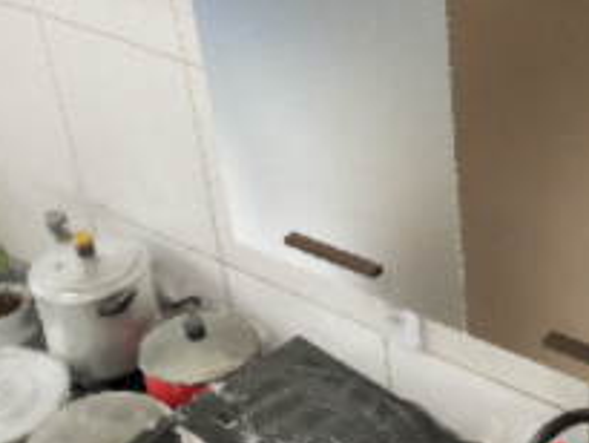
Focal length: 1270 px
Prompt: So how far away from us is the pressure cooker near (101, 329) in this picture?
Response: 2.3 m.

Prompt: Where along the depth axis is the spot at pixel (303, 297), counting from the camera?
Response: 2.2 m.

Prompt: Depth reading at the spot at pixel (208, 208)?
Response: 2.3 m.

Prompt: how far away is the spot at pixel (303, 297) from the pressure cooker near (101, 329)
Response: 0.4 m.

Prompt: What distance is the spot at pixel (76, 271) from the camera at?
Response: 2.3 m.

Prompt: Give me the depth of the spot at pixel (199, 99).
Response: 2.2 m.

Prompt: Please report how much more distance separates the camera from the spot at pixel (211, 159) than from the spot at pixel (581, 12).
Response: 1.0 m.

